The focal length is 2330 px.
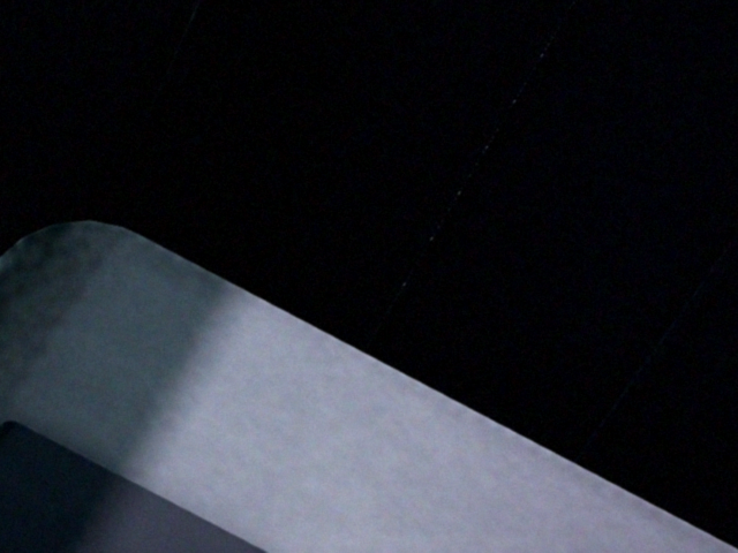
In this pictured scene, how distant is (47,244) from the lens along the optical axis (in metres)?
0.784

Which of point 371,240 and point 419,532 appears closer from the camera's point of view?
point 419,532

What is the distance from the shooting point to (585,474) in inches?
31.54

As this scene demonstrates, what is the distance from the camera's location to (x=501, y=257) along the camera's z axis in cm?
90.5

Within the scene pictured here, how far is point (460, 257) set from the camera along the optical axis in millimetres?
912

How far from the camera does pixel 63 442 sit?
0.709m

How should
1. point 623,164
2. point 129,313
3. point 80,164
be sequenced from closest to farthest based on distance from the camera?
point 129,313 → point 623,164 → point 80,164

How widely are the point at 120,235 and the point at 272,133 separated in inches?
5.34

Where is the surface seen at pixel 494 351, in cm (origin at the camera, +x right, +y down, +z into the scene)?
(5.0, 3.0, 92.9)

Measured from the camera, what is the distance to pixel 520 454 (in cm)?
79.1

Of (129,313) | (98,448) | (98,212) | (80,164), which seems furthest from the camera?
(80,164)

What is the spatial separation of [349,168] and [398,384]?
14.1 centimetres

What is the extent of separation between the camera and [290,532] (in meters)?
0.720

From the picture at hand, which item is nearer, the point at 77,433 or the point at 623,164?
the point at 77,433

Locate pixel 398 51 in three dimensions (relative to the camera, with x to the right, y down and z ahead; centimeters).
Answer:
(1.1, -8.4, 87.4)

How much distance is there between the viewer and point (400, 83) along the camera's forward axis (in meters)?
0.881

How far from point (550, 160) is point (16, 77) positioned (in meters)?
0.380

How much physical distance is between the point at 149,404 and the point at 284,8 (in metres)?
0.207

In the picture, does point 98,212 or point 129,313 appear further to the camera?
point 98,212

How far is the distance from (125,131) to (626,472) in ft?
0.816

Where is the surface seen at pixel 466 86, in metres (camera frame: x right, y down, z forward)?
(0.036, -0.071, 0.871)

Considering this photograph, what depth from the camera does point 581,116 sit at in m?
0.860

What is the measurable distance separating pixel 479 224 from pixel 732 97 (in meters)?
0.118
